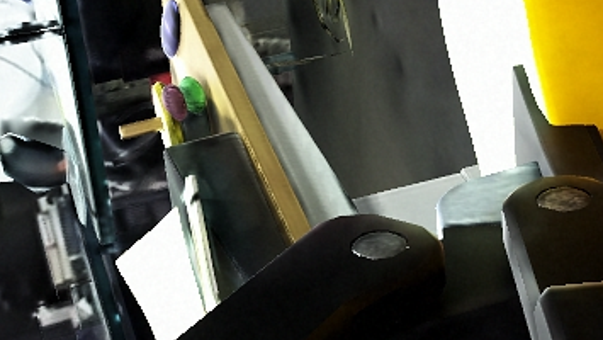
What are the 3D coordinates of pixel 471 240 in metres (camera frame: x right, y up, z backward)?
(0.017, -0.007, -0.132)

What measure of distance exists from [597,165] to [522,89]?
0.023m

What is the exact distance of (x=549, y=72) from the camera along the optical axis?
14.9 centimetres

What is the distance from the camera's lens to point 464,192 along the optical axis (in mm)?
142

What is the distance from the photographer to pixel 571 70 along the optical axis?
0.488 feet

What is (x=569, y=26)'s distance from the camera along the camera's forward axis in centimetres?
15.1

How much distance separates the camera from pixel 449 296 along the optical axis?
12.3 cm

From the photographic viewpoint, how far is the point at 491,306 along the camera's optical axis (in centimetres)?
12.1

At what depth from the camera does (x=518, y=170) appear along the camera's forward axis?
14.6 centimetres

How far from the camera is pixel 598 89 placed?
14.7 cm

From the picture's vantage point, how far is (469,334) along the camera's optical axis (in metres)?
0.121

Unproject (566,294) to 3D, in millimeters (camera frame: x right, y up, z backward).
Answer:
(21, -10, -103)

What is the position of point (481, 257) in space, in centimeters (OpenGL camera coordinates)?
(1.8, -0.9, -12.9)

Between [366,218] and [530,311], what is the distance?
0.022m
